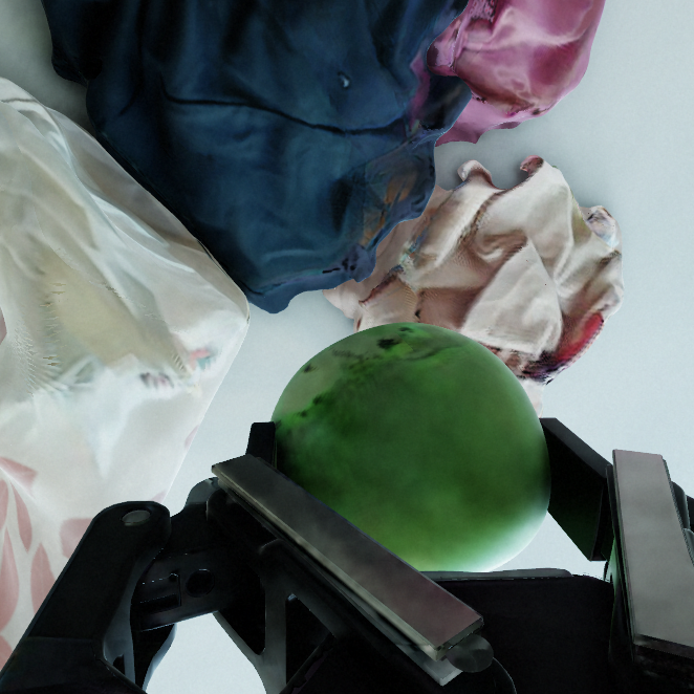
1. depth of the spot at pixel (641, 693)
Depth: 68 millimeters.
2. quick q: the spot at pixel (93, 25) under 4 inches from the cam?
no
